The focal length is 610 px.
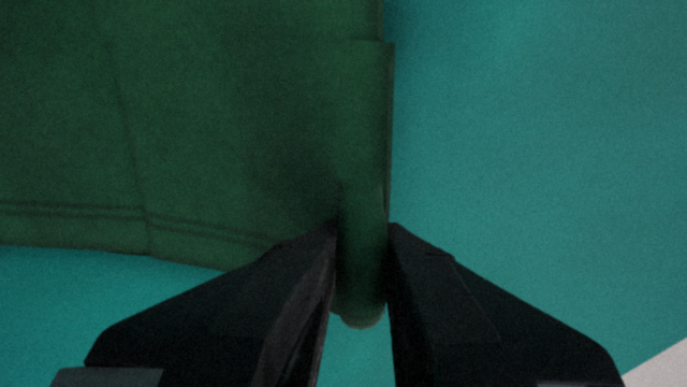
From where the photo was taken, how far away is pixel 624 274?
8.15 inches

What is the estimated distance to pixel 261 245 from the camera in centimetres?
18.4

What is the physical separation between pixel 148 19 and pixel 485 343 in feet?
0.39

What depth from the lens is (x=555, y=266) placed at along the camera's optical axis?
8.14 inches

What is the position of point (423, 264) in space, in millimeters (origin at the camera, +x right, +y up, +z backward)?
(16, -14, -123)

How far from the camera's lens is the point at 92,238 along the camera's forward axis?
200 mm

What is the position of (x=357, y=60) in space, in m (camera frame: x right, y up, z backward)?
(0.003, 0.032, -0.146)

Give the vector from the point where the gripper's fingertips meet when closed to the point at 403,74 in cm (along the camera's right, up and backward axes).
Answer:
(1.2, 4.4, -1.2)

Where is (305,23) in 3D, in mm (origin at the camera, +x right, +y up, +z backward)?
(-9, 41, -147)

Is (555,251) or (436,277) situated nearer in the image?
(436,277)

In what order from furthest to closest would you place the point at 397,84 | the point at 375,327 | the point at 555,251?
the point at 375,327, the point at 555,251, the point at 397,84

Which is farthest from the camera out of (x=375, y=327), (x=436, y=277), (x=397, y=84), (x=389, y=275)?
(x=375, y=327)

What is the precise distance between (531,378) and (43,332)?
0.21 metres

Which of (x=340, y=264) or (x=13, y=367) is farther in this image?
(x=13, y=367)

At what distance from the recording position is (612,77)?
0.560 ft

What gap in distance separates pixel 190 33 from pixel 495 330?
10.9cm

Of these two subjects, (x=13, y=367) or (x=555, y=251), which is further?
(x=13, y=367)

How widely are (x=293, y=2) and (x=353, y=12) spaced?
0.01 meters

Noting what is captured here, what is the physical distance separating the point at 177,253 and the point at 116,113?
49 mm

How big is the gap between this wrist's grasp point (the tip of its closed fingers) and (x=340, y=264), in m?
0.02

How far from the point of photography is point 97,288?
0.23 m

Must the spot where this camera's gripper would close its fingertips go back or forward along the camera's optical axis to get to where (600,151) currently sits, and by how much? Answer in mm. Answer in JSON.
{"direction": "forward", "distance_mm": 21}

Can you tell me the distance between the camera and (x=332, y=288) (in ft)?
0.49

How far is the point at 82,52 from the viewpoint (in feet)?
0.54

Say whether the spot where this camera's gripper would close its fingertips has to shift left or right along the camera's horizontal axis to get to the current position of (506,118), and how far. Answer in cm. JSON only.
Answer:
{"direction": "right", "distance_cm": 4.3}

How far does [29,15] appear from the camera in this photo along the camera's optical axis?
162 millimetres

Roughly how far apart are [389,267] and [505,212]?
0.07 metres
